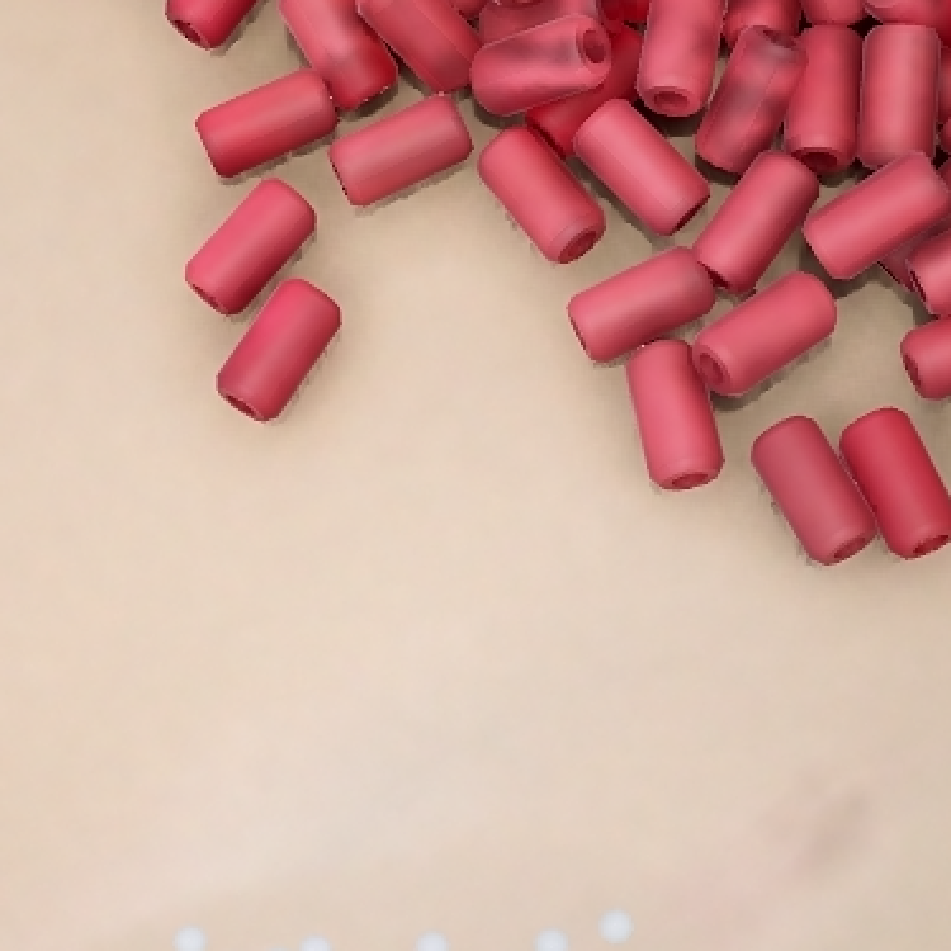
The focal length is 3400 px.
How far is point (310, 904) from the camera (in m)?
0.249
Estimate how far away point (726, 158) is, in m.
0.256
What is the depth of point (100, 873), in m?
0.252
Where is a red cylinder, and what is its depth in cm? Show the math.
Position in the image: (417, 138)
Edges: (337, 179), (463, 120)
Apparent size = √((463 - 337)² + (179 - 120)²) = 139 px
Physical size ≈ 1.1 cm
Distance from the camera = focal length × physical size / apparent size = 3400 × 1.1 / 139 = 26.9 cm
